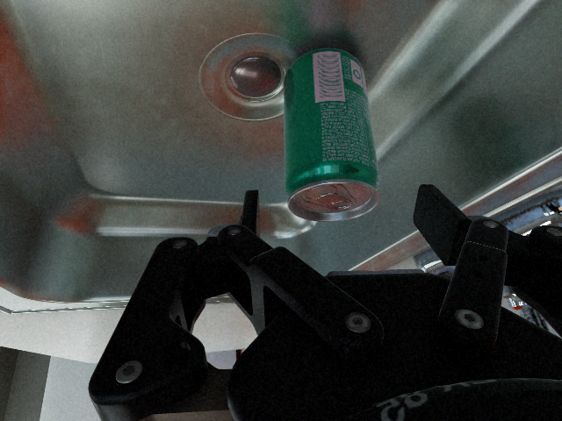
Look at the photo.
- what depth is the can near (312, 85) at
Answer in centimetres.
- 19.9 centimetres
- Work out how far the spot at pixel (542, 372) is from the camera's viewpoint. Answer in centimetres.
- 6.9 centimetres
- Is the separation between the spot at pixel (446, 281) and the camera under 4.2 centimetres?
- No
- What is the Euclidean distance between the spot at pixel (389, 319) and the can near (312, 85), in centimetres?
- 15.7 centimetres
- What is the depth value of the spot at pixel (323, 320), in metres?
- 0.075 metres
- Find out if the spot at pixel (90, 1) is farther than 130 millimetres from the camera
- Yes
